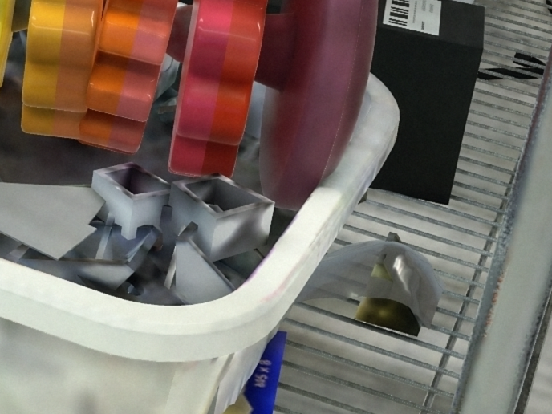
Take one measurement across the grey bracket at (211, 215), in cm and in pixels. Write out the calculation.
Real span ≈ 4.8 cm
Endpoints: (170, 194), (267, 244)
Span in the image = sqrt((267 - 170)^2 + (244 - 194)^2) = 109 px
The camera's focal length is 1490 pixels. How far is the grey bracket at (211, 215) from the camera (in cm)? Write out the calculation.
Distance = focal length * real span / span in the image = 1490 * 4.8 / 109 = 65.6 cm
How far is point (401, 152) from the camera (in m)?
0.99
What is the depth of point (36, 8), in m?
0.67
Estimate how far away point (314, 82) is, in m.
0.67
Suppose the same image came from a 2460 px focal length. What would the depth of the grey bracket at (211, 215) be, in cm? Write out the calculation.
Distance = focal length * real span / span in the image = 2460 * 4.8 / 109 = 108.3 cm
